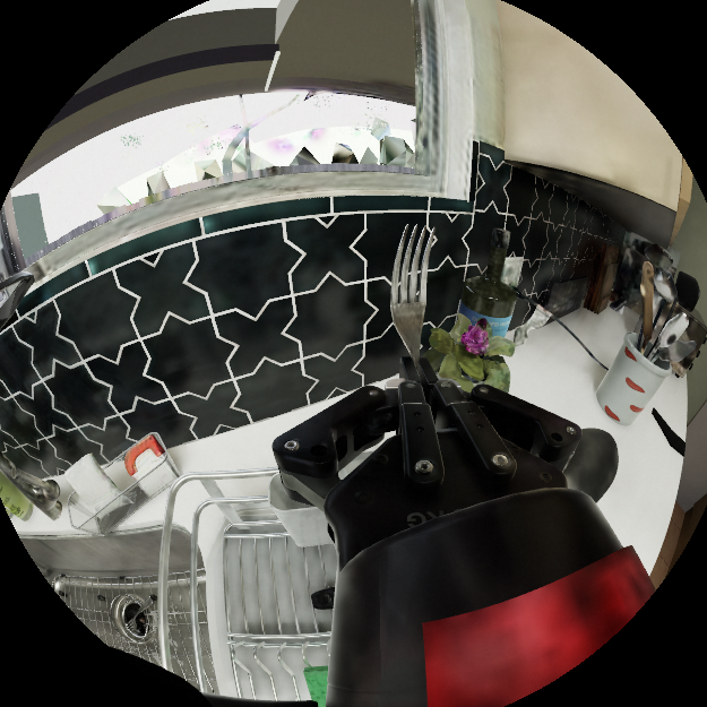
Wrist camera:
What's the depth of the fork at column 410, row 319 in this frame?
The depth is 15.6 cm.
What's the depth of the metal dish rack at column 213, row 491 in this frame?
The depth is 22.5 cm.
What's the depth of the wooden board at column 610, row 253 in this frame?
The depth is 69.3 cm.
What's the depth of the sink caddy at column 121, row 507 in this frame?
The depth is 23.2 cm.
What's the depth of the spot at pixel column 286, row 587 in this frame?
The depth is 21.5 cm.
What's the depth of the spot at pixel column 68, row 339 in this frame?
The depth is 20.1 cm.
